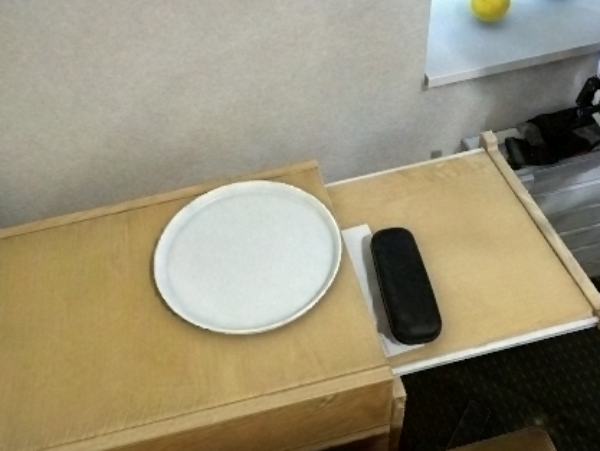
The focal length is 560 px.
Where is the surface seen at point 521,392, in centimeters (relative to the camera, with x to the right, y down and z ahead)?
(54.4, 41.0, 137.6)

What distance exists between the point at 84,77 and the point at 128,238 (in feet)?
0.814

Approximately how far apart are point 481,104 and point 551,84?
0.136 m

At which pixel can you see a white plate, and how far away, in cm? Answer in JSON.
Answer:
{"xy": [258, 234], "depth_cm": 80.8}

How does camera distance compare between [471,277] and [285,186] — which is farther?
[285,186]

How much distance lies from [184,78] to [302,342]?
0.446 meters

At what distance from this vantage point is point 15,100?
0.821 m

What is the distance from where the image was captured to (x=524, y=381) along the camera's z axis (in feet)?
4.575

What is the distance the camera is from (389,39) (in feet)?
2.912

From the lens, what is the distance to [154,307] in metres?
0.751

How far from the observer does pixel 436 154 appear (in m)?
1.106

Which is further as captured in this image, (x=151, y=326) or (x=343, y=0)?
(x=343, y=0)

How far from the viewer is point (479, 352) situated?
2.329 ft

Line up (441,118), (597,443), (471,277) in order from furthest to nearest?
(597,443) → (441,118) → (471,277)

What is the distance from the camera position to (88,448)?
63.0 cm

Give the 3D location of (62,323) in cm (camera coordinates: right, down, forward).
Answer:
(-32.2, 13.2, 74.7)

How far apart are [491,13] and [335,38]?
0.334 meters

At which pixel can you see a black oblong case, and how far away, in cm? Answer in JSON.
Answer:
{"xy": [409, 297], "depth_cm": 72.6}

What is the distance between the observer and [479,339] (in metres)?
0.721
